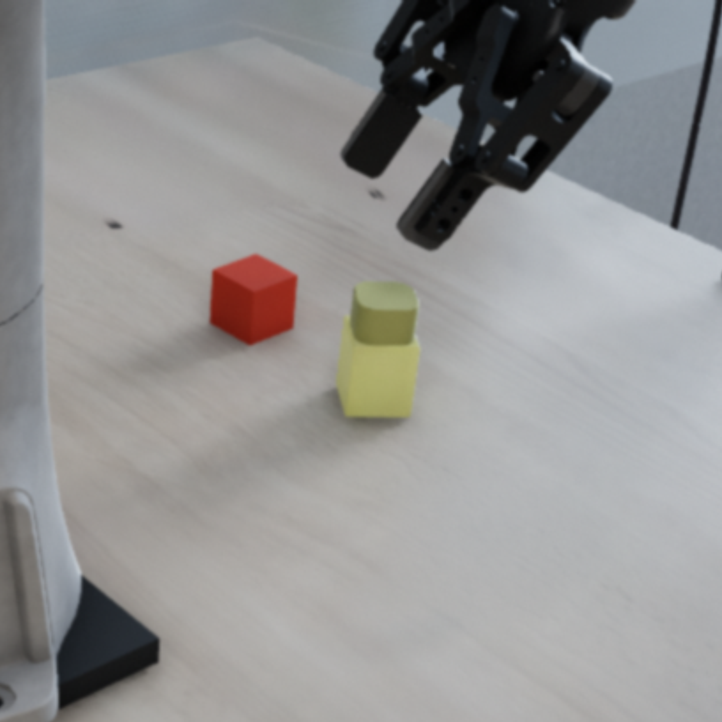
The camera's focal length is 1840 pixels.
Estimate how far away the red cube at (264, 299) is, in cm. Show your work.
Real span ≈ 4.2 cm
Edge pixels: (210, 295), (295, 302)
Span in pixels = √((295 - 210)² + (302 - 295)²) = 85 px
Distance from the camera = focal length · real span / span in pixels = 1840 · 4.2 / 85 = 90.9 cm
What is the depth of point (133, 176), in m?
1.07
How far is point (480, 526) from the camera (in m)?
0.78
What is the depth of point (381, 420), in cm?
84.7
